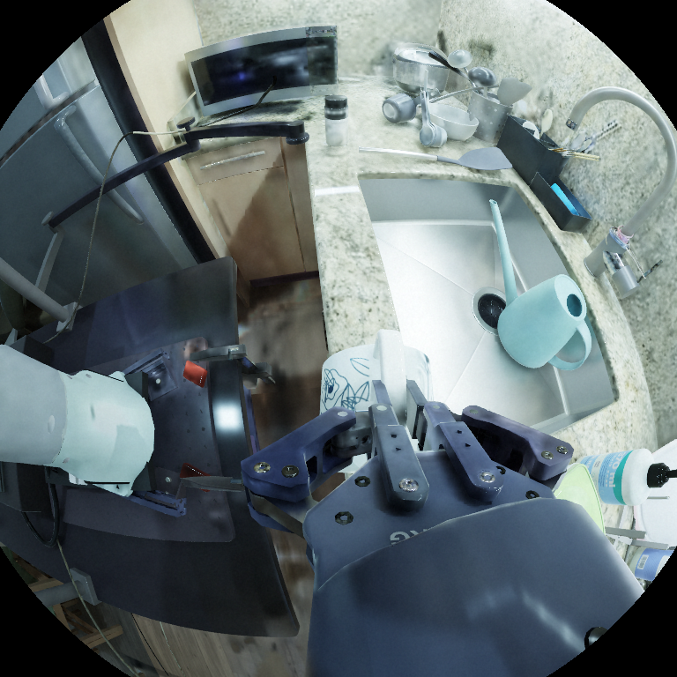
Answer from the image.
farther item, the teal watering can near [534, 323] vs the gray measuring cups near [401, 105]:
gray measuring cups
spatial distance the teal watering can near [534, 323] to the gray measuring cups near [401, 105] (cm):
59.8
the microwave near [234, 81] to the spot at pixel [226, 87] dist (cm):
3.4
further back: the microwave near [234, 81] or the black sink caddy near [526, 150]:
microwave
